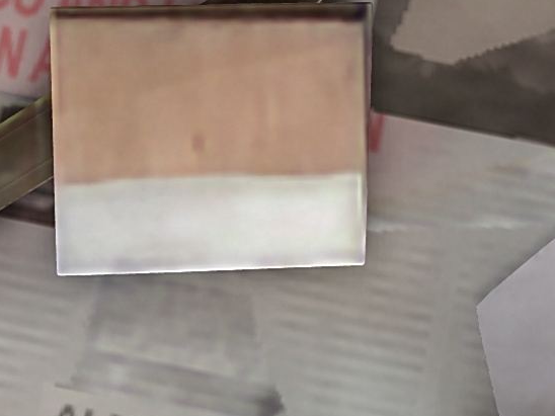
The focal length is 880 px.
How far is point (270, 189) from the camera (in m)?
0.20
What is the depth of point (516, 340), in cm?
22.1
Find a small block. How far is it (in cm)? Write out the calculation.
Position in the image: (249, 140)
Opposite edges: (52, 141), (368, 136)
Apparent span = √((368 - 52)² + (141 - 136)²) = 316 px
Physical span ≈ 7.1 cm
Depth = focal length · physical span / apparent span = 880 · 7.1 / 316 = 19.8 cm
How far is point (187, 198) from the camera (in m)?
0.20
